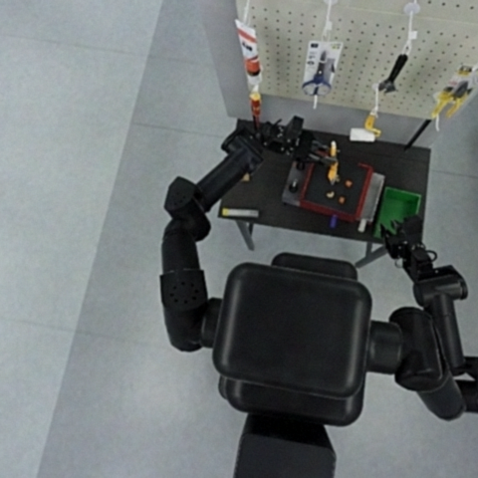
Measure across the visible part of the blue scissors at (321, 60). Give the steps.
Physical size: about 7.9 cm
Endpoints: (306, 56), (337, 64)
Size in pixels = sqrt((337 - 306)^2 + (64 - 56)^2) = 32 px
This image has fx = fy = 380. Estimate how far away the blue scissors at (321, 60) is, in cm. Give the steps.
Distance from the camera = focal length * physical size / size in pixels = 380 * 7.9 / 32 = 93.8 cm
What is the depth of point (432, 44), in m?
0.898
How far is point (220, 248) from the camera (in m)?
2.269
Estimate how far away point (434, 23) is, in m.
0.838
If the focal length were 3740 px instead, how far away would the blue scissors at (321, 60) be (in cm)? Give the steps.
Distance from the camera = focal length * physical size / size in pixels = 3740 * 7.9 / 32 = 923.3 cm
